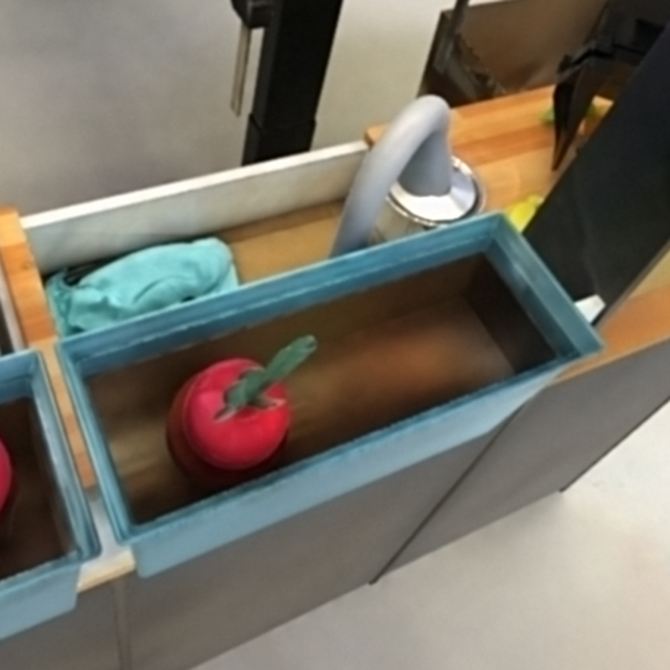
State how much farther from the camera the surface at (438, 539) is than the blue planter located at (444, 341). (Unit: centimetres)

about 56.2 cm

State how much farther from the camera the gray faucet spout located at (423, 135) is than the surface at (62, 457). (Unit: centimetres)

about 7.9 cm

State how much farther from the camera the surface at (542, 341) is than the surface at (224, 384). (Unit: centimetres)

about 9.1 cm

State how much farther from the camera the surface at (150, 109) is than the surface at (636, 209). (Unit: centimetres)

about 99.9 cm

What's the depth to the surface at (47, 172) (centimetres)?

about 132.5 cm

